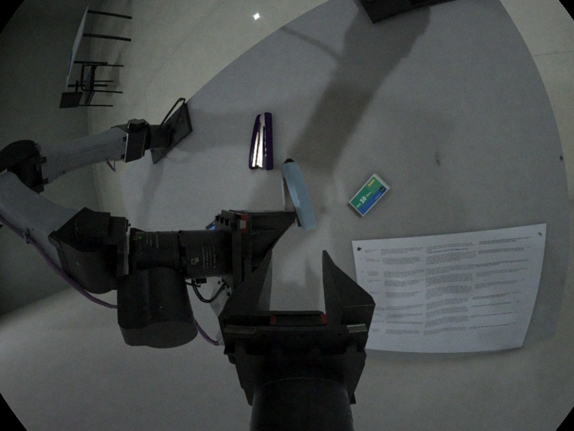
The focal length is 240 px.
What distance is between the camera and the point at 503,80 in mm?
167

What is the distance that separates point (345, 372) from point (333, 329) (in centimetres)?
3.6

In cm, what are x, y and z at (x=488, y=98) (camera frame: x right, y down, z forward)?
(24.6, -14.3, 18.7)

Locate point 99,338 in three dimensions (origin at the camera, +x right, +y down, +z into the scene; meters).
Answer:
(-0.818, 0.536, 0.696)

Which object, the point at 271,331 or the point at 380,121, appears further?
the point at 380,121

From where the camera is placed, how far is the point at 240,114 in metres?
0.394

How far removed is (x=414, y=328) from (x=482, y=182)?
0.239m

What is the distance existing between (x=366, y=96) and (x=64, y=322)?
1937 mm

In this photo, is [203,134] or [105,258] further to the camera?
[203,134]

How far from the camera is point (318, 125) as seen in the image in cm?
32.3

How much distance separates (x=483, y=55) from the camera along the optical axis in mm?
171

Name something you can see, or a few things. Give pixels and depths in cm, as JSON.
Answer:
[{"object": "green blue staple box", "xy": [361, 200], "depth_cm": 30.2}, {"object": "white printed paper", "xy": [428, 301], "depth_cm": 28.7}, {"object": "purple stapler", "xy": [259, 153], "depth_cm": 37.2}, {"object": "light blue stapler", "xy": [290, 188], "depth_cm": 29.5}]

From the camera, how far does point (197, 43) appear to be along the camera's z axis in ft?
4.531

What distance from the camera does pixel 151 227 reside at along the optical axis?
0.701 m

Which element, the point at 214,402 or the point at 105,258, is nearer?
the point at 105,258

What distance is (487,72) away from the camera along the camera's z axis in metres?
0.177

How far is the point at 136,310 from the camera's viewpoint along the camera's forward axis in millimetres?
158

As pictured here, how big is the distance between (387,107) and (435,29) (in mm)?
138
